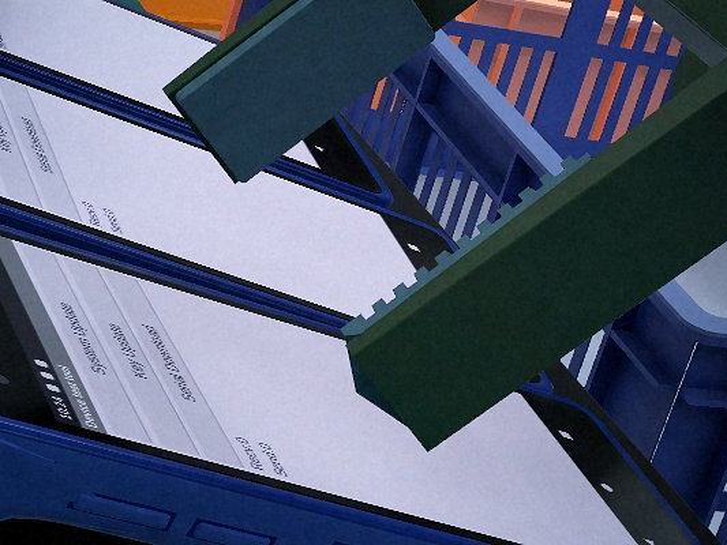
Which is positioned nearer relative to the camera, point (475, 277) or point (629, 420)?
point (475, 277)

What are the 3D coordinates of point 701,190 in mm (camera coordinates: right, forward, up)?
(51, 373, 13)

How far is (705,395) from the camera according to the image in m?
1.025

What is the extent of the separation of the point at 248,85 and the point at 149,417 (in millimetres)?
72

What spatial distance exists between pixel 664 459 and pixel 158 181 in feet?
1.832

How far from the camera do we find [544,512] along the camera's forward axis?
0.454 metres

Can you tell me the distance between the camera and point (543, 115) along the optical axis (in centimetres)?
162.9

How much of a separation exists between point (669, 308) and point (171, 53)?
1.456 ft

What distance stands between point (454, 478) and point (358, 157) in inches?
7.09

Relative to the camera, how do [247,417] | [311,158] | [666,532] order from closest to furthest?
[247,417], [666,532], [311,158]

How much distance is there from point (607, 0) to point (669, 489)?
3.608 feet

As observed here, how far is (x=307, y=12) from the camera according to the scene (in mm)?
444

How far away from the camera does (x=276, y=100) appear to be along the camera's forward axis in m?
0.450

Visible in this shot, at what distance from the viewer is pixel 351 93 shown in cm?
45.5

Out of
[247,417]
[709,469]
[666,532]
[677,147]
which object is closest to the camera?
[677,147]

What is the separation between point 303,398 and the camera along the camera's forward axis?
0.447 metres

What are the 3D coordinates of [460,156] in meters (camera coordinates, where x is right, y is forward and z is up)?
(0.048, 1.206, 0.057)

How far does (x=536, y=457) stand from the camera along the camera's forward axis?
1.569 feet

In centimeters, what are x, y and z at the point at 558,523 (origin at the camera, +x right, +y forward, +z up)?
(3.6, 45.2, -4.6)

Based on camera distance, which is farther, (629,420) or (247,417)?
(629,420)

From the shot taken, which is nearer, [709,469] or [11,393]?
[11,393]

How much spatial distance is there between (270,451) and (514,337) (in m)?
0.061

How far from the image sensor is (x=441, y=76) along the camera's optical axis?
4.111ft
